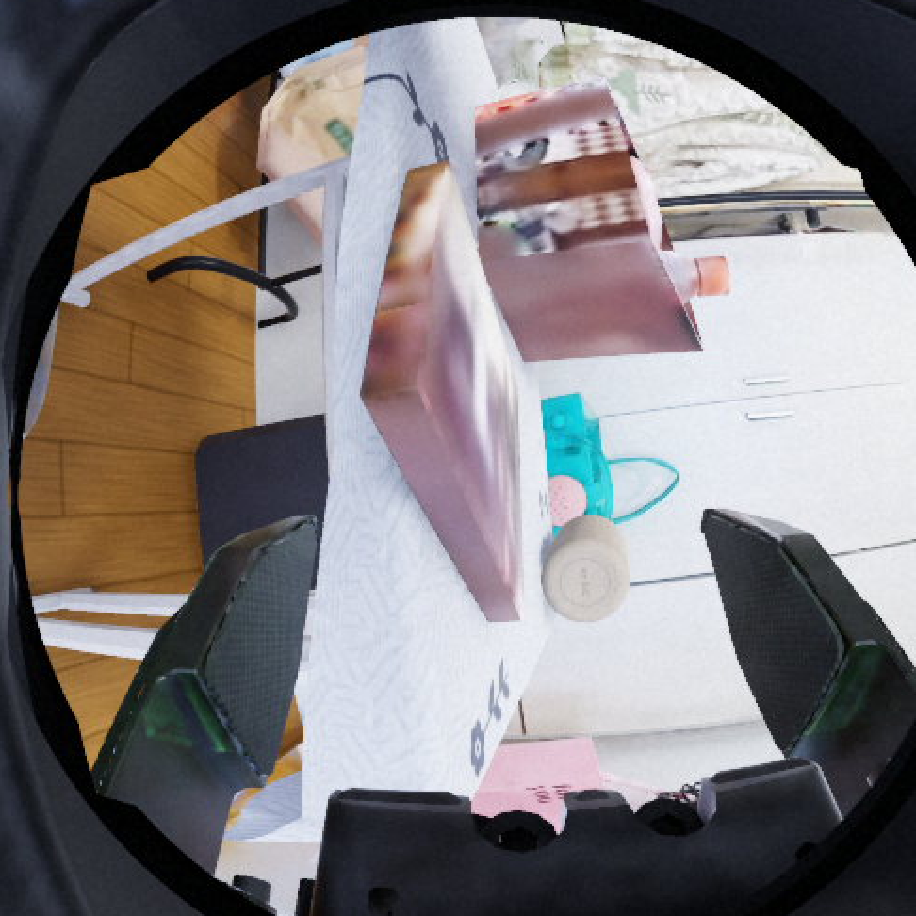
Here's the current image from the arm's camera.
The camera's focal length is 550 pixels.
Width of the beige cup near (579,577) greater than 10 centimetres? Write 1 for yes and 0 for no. 0
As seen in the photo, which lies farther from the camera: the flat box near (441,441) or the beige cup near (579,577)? beige cup
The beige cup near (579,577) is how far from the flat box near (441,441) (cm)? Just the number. 30.8
